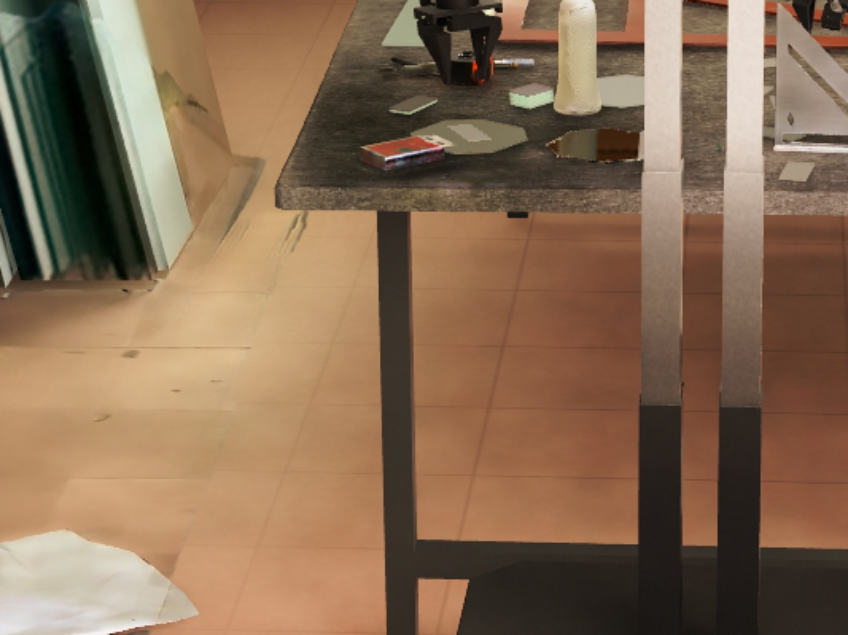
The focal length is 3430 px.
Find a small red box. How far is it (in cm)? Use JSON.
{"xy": [427, 147], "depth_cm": 440.4}
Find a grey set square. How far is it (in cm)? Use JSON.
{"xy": [821, 107], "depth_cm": 441.8}
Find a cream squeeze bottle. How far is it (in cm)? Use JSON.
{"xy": [583, 23], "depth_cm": 455.6}
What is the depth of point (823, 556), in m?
4.603
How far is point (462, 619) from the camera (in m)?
4.311
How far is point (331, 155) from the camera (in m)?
4.439
